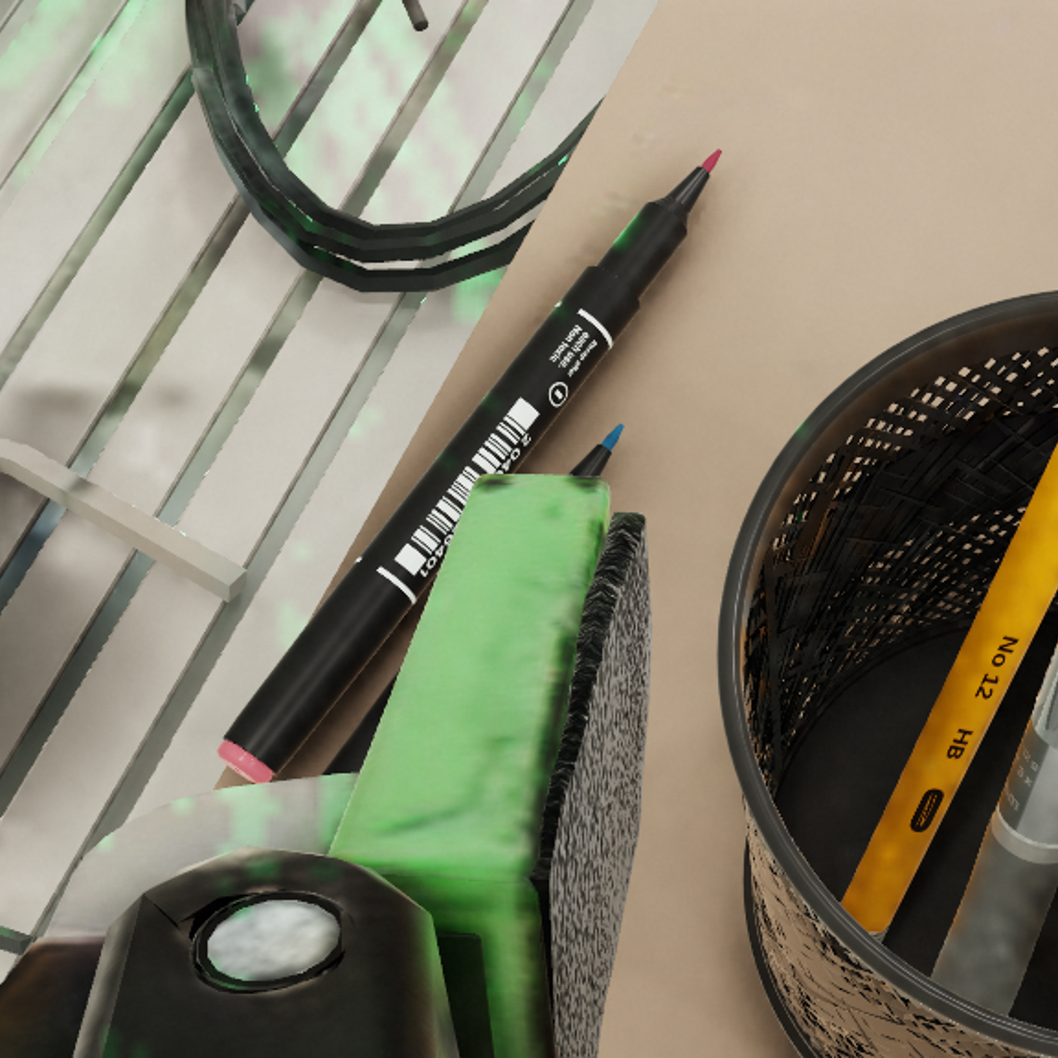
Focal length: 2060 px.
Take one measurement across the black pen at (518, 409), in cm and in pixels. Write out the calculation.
Actual span: about 12.4 cm
Opposite edges: (237, 772), (720, 150)
Span in the image = sqrt((720 - 237)^2 + (772 - 150)^2) = 788 px
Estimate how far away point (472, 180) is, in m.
0.511
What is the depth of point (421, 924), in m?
0.073
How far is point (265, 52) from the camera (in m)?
0.522
